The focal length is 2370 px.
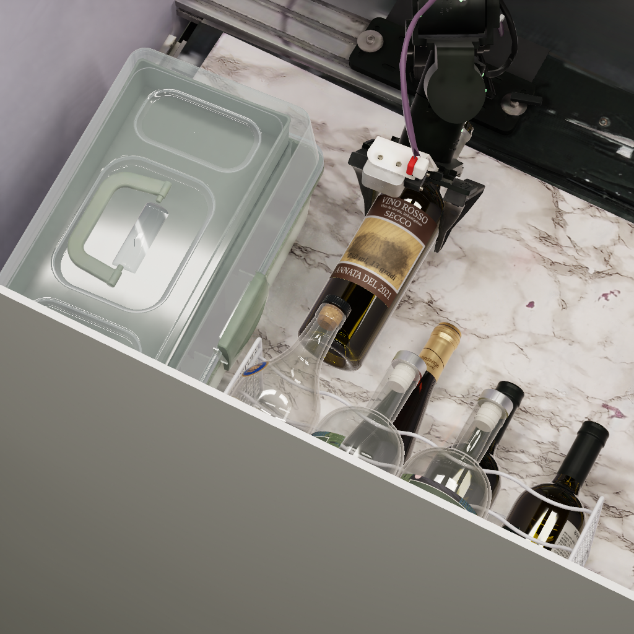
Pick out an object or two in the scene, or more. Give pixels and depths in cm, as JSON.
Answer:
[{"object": "white wire rack", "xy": [584, 540], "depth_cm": 222.3}]

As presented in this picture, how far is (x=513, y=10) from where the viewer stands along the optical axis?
2.648 m

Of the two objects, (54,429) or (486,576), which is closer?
(486,576)

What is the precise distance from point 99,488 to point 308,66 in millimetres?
1048

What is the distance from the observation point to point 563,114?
2584 millimetres

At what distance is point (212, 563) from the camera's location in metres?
1.691

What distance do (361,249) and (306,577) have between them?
0.823 m

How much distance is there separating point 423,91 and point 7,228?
46.5 cm

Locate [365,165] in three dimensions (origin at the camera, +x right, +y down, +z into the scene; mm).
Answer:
(47, -148, 2316)

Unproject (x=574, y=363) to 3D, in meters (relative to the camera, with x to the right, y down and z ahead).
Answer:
(0.266, 0.048, 2.449)

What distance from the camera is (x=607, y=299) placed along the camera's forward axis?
8.144 feet

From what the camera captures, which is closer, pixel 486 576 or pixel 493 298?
pixel 486 576

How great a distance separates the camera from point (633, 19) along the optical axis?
8.662 feet

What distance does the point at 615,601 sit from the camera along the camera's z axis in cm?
136.7

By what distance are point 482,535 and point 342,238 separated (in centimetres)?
115.6

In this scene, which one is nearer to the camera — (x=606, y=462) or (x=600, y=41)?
(x=606, y=462)

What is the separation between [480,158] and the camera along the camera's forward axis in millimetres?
2562

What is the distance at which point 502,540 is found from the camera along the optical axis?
1.375 metres
